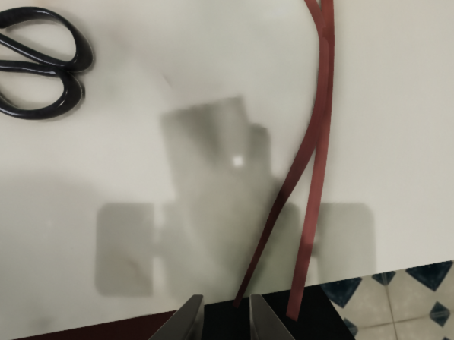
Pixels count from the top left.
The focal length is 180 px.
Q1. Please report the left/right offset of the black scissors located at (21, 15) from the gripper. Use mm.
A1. Left 155 mm

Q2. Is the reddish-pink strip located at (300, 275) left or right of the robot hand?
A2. Right

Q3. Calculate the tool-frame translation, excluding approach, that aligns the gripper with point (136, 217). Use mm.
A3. Left 72 mm and up 15 mm

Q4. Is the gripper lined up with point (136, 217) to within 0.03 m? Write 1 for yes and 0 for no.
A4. 0

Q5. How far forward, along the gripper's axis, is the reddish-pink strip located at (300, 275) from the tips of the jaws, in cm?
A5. 6.1 cm

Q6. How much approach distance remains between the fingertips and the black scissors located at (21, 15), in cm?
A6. 5.9 cm

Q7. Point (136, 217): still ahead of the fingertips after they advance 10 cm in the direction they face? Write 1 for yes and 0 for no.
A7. 0

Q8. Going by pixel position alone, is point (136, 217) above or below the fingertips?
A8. Above

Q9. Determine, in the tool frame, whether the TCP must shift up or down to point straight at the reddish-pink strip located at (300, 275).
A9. Down

